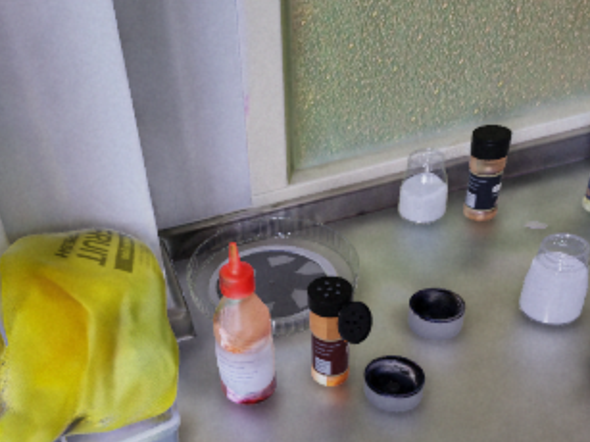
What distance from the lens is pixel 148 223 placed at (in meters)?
0.679

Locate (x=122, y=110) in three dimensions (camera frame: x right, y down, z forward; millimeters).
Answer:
(-159, -102, 609)

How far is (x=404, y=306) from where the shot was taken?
794 millimetres

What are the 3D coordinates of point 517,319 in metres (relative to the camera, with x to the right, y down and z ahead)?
(0.221, 0.107, 0.771)

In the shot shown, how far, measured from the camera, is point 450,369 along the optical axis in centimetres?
71.2

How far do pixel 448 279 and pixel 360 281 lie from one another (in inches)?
3.75

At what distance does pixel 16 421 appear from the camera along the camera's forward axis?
469mm

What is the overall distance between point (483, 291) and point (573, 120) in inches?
12.75

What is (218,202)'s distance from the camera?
891 millimetres

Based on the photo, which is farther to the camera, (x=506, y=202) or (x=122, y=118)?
(x=506, y=202)

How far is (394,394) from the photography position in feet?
2.143

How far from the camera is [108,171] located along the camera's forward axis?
63.4 centimetres

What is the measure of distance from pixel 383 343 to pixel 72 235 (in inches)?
13.72

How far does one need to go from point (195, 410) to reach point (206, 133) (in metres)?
0.343

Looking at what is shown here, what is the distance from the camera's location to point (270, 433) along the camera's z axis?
0.643m
